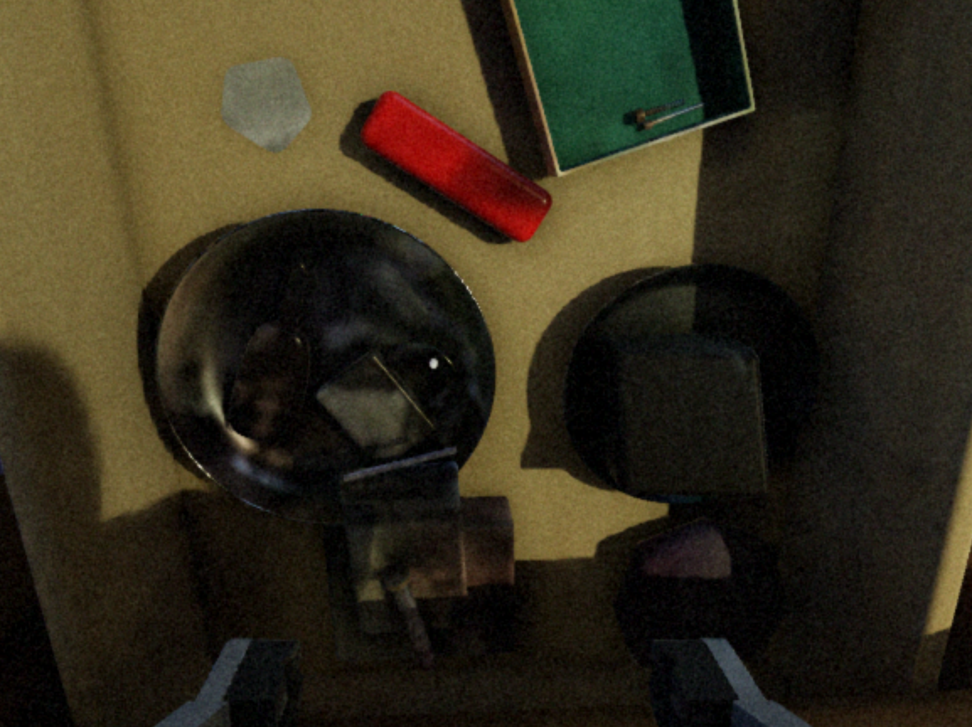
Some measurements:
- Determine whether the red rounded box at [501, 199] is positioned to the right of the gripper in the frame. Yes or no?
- yes
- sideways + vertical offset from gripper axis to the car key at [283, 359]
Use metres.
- 0.071 metres left, 0.040 metres up
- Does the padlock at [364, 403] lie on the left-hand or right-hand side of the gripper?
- left
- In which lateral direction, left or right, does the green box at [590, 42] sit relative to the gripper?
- right
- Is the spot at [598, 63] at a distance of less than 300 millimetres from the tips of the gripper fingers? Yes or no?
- yes
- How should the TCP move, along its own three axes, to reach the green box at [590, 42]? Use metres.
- 0.045 metres right, 0.157 metres up, 0.109 metres forward
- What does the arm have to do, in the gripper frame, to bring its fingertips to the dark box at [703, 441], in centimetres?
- 8.7 centimetres right, 1.4 centimetres up, 8.7 centimetres forward
